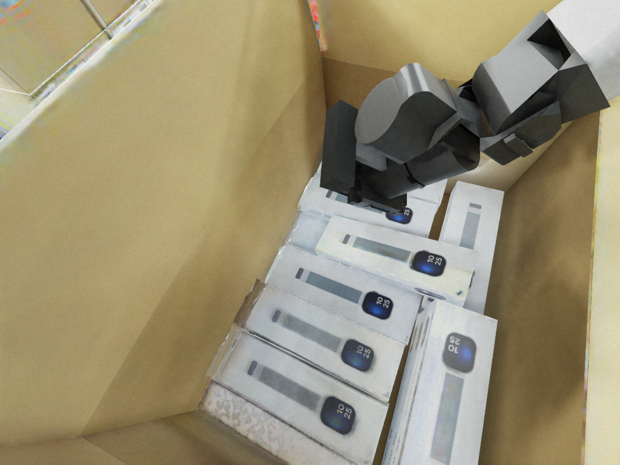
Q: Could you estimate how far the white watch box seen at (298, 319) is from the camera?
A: I'd estimate 0.422 meters.
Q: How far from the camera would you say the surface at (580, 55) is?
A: The surface at (580, 55) sits about 0.177 meters away.
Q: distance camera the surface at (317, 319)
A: Maybe 0.419 meters.
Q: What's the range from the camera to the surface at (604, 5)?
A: I'd say 0.173 meters.
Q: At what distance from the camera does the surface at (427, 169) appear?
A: 0.275 meters, roughly.
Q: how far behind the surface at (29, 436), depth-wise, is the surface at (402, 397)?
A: Roughly 0.188 meters farther from the camera.
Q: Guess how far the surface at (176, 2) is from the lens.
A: Maybe 0.234 meters.
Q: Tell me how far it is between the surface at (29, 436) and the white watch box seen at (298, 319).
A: Just about 0.289 meters.
